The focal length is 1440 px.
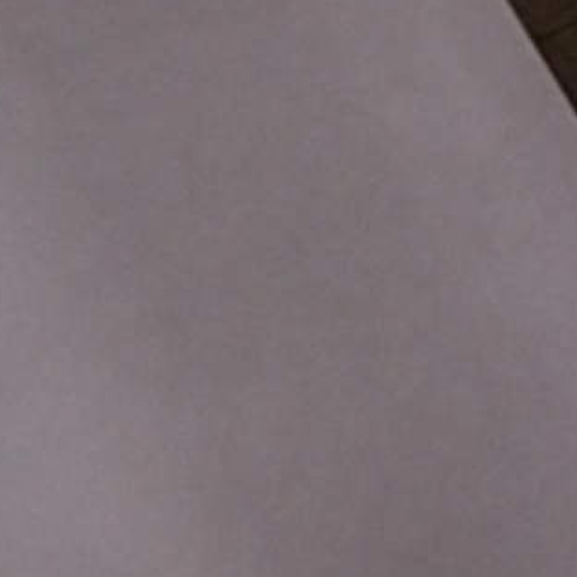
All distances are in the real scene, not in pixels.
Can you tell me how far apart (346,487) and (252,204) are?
48 mm

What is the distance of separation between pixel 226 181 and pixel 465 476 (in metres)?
0.060

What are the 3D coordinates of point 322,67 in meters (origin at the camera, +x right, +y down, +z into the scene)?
(0.006, -0.037, 0.237)

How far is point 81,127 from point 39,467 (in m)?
0.055

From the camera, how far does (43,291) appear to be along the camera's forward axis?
0.227 m

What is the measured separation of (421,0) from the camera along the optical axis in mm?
241

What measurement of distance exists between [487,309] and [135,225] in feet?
0.189

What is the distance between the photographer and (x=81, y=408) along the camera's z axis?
222 mm

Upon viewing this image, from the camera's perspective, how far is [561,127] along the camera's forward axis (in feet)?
0.772

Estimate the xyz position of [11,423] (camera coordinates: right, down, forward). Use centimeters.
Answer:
(-4.3, 2.1, 22.1)

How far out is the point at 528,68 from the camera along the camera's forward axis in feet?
0.780

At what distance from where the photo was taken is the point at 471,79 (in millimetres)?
237

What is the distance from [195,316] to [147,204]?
0.020m

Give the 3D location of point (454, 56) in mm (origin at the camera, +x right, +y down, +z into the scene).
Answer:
(28, -39, 238)

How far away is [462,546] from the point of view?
21.8cm

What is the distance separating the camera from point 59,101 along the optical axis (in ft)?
0.770

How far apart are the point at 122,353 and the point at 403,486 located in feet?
0.158

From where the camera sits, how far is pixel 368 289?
0.747 ft
